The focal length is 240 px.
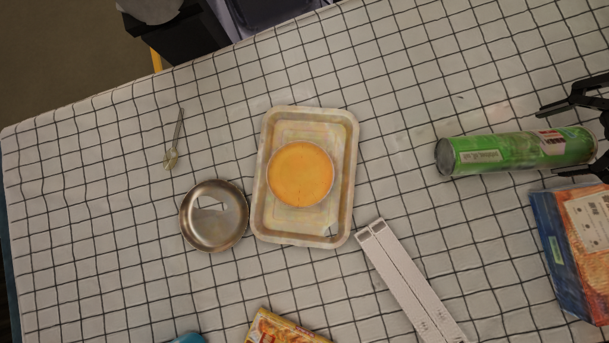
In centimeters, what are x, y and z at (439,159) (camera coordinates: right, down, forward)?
(24.1, -2.1, 41.9)

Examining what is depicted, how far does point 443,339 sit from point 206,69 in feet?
2.172

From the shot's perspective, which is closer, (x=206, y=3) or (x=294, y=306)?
(x=294, y=306)

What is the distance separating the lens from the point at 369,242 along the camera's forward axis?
1.356 feet

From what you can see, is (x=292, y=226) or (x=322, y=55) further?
(x=322, y=55)

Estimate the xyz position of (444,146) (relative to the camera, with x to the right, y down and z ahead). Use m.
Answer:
(0.237, -0.042, 0.399)

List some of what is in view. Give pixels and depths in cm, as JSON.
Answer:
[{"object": "metal plate", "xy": [214, 224], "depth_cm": 46.1}, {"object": "green chip can", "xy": [482, 156], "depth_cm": 36.5}, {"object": "long white slab", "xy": [395, 266], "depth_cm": 40.7}, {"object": "spoon", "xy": [168, 158], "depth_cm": 48.3}]

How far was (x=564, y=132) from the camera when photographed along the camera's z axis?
1.185 ft

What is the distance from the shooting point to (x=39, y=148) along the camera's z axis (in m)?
0.519

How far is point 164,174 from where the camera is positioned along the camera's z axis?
487mm

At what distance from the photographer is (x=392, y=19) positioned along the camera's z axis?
1.544 ft

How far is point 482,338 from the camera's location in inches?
15.37

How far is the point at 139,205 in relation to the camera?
0.485m

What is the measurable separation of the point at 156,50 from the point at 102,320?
0.597 m

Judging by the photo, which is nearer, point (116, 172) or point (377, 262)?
point (377, 262)

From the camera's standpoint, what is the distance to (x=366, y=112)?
0.456 m

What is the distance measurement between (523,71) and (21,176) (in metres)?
1.042

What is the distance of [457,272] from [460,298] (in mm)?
41
